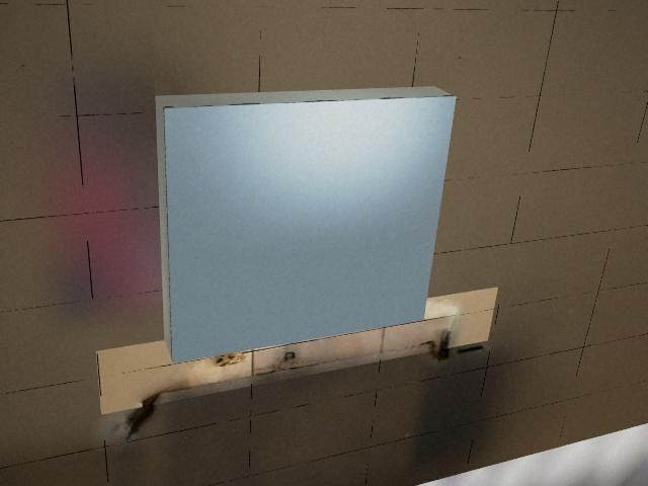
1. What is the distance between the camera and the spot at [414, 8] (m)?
2.44 m
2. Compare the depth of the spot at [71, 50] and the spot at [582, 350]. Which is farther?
the spot at [582, 350]
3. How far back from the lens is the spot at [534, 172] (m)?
2.96 m
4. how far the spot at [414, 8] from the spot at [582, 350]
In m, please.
2.00 m
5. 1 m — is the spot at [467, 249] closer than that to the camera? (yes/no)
no
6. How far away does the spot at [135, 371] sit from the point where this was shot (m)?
2.63 m
